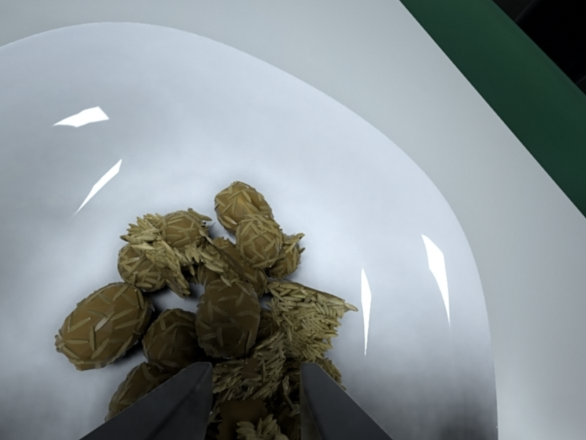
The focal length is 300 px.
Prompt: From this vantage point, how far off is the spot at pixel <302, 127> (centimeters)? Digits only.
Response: 13.9

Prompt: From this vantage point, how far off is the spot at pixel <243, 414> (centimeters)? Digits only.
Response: 8.9

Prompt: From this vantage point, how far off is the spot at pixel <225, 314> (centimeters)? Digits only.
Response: 9.2

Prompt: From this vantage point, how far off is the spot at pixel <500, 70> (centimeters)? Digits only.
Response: 35.6

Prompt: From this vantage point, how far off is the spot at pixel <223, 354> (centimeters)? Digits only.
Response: 9.4

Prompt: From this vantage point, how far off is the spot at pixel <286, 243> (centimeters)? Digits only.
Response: 12.1

